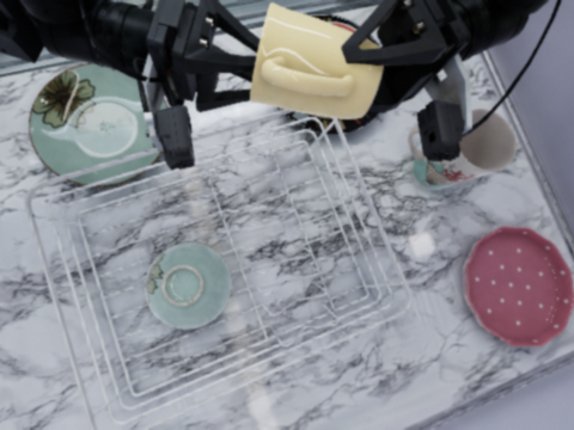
Q: In three-dimensional space, how far apart are the yellow mug at [280, 77] and the white wire dish rack at [77, 370]? Tell me briefly.
A: Roughly 0.377 m.
Q: What's the depth to the yellow mug at [280, 77]? Tell me briefly.
A: Looks like 0.256 m.
Q: Is pixel [108, 247] or the pink scalloped plate at [512, 298] the nearer one? Answer in a sentence.
A: Pixel [108, 247] is the nearer one.
Q: Report the point-to-point distance between pixel [382, 301] and the pink scalloped plate at [512, 298]. Tell me briefly.
A: Roughly 0.229 m.
Q: Does pixel [281, 55] appear closer to the camera than the white wire dish rack at [77, 370] in this picture?
A: yes
Q: Give me the range from the camera to pixel [104, 423]. Tell me briefly.
A: Estimated at 0.486 m.
Q: Camera-wise, pixel [272, 78] or pixel [382, 301], which is closer? Answer in a sentence.
A: Pixel [272, 78] is closer to the camera.
